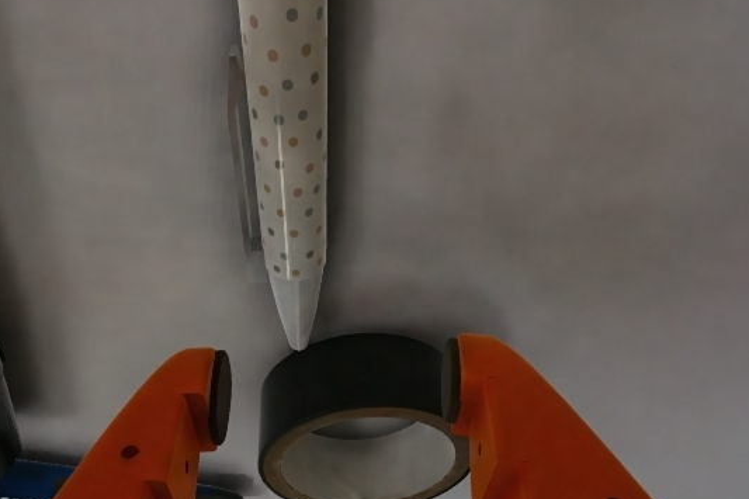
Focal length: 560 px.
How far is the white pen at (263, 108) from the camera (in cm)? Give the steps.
Physical span: about 1.3 cm
Endpoints: (227, 108), (327, 108)
Apparent span = 327 - 227 = 100 px
Distance from the camera = focal length * physical span / apparent span = 560 * 1.3 / 100 = 7.3 cm
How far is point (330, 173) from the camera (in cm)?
9.1
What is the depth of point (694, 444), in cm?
15.6
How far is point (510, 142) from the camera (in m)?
0.09
